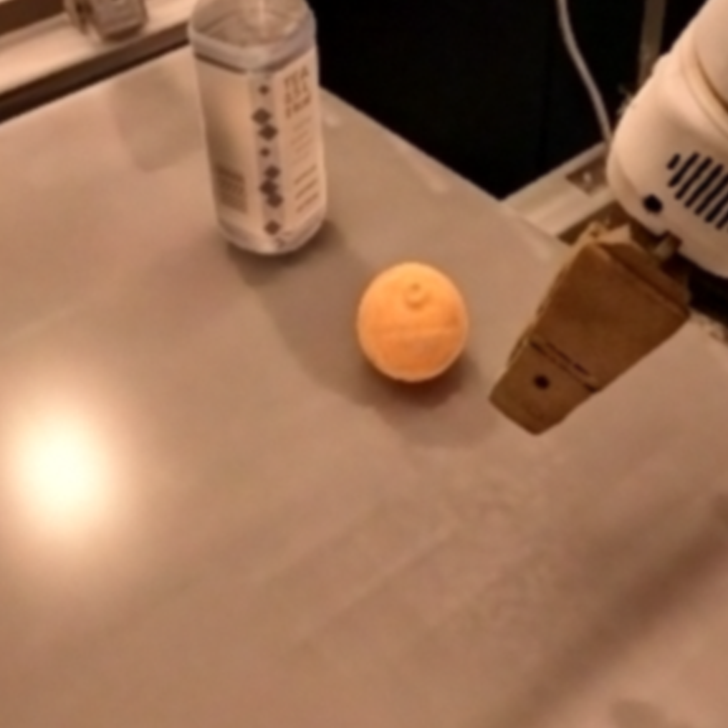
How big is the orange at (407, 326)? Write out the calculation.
Physical span ~ 5.8 cm
Opposite edges: (371, 363), (452, 283)
Apparent span = sqrt((452 - 371)**2 + (363 - 283)**2) = 114 px
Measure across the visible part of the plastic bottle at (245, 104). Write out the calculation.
Physical span ~ 6.5 cm
Opposite edges: (199, 108), (318, 100)
Apparent span = sqrt((318 - 199)**2 + (108 - 100)**2) = 119 px
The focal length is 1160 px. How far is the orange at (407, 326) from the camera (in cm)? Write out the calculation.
Depth = focal length * physical span / apparent span = 1160 * 5.8 / 114 = 59.0 cm
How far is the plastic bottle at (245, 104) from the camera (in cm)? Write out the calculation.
Depth = focal length * physical span / apparent span = 1160 * 6.5 / 119 = 63.4 cm
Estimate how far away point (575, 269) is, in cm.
42.1
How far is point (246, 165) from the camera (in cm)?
64.2
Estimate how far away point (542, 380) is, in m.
0.446
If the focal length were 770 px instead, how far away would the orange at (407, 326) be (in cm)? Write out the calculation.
Depth = focal length * physical span / apparent span = 770 * 5.8 / 114 = 39.2 cm
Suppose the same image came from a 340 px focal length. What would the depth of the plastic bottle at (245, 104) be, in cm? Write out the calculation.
Depth = focal length * physical span / apparent span = 340 * 6.5 / 119 = 18.6 cm
